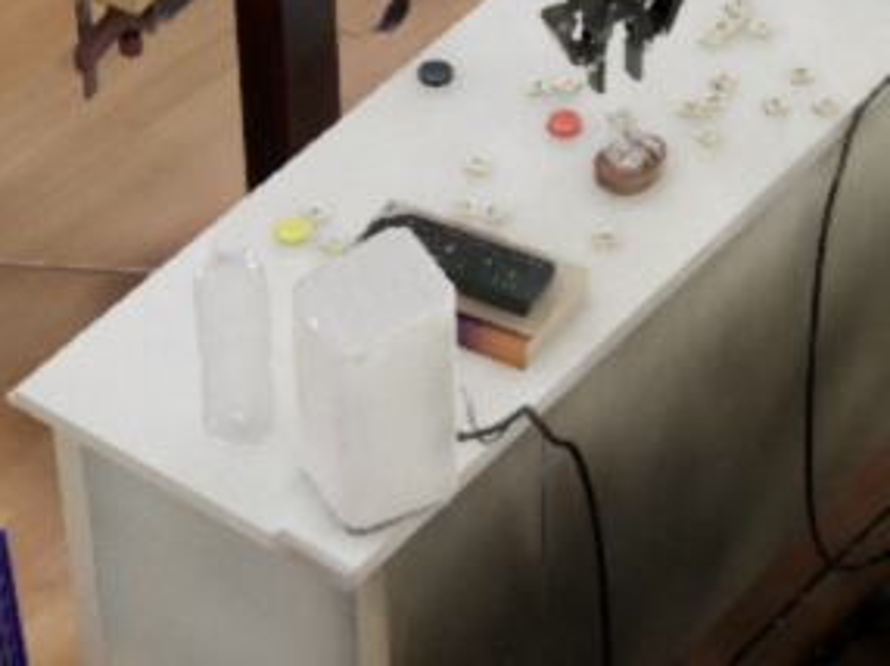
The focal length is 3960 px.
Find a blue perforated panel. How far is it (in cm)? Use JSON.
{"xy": [4, 627], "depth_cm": 371.9}
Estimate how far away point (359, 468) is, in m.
3.081
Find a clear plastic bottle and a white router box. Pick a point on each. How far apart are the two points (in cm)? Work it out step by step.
Clear plastic bottle: at (231, 315), depth ≈ 312.1 cm
White router box: at (390, 325), depth ≈ 302.0 cm
Gap across the image ≈ 11.7 cm
Depth gap = 312.1 - 302.0 = 10.1 cm
Distance = √(gap across the image² + depth gap²) = √(11.7² + 10.1²) = 15.5 cm
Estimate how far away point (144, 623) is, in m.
3.472
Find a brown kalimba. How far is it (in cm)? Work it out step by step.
Position in the image: (617, 175)
Opposite edges: (595, 163), (665, 163)
Size in pixels = 665 - 595 = 70 px
Physical size ≈ 6.0 cm
Distance = focal length × physical size / size in pixels = 3960 × 6.0 / 70 = 339.4 cm
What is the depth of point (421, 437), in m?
3.087
